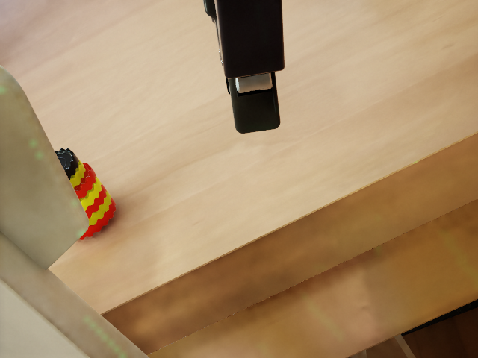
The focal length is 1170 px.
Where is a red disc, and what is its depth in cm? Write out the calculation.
Location: (105, 219)
Opposite edges: (88, 237), (115, 203)
Apparent size = √((115 − 88)² + (237 − 203)²) = 43 px
Real size ≈ 2.5 cm
Depth = focal length × real size / apparent size = 1170 × 2.5 / 43 = 68.0 cm
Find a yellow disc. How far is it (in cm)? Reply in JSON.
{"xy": [94, 215], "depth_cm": 63.0}
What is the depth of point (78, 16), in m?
0.88
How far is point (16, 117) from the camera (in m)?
0.44
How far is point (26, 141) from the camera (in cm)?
44.5
